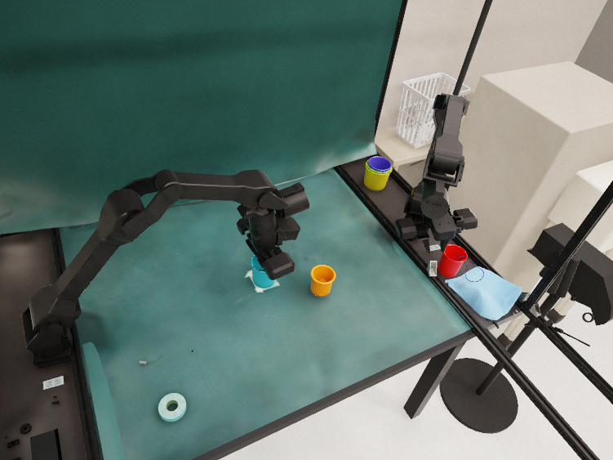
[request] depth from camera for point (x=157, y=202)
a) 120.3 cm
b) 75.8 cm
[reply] b) 75.8 cm
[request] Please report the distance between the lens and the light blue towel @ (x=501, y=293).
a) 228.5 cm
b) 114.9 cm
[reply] b) 114.9 cm
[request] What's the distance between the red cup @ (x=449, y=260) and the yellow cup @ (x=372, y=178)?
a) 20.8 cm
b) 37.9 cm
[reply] b) 37.9 cm
